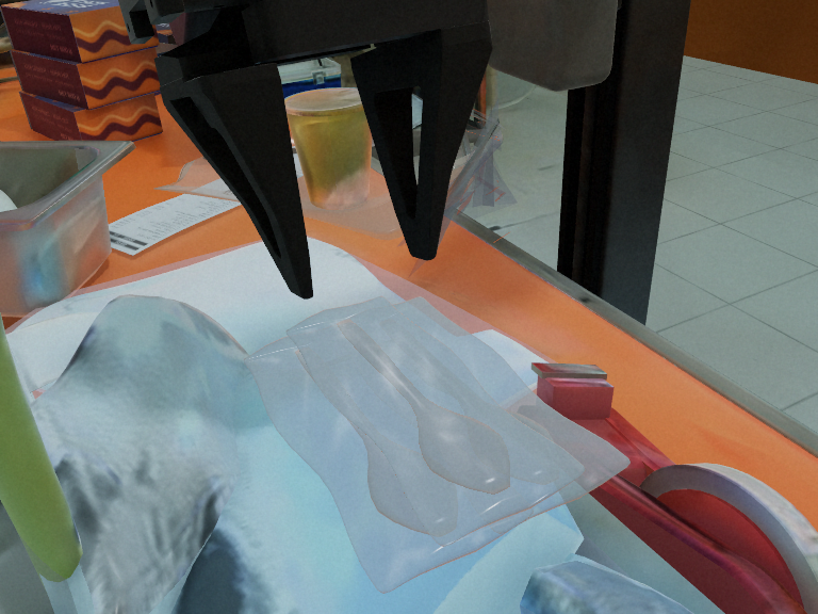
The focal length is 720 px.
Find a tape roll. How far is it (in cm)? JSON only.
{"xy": [748, 526], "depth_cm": 23.8}
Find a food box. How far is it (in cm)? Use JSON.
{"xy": [132, 70], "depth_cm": 88.9}
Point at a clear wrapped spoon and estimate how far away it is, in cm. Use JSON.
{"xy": [432, 408], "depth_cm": 22.8}
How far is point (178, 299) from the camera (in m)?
0.51
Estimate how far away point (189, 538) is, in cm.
21.9
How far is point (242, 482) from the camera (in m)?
0.24
